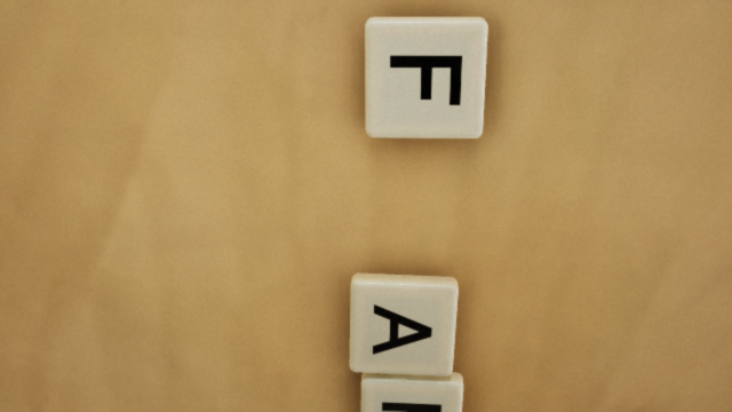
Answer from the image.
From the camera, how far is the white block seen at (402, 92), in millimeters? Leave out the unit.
118
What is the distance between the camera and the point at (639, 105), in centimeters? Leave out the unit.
12.1
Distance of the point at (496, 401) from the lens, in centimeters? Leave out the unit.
14.2
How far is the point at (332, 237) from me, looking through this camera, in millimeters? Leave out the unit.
132
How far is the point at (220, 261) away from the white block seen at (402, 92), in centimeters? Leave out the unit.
4.5
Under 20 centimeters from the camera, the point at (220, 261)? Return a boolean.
true
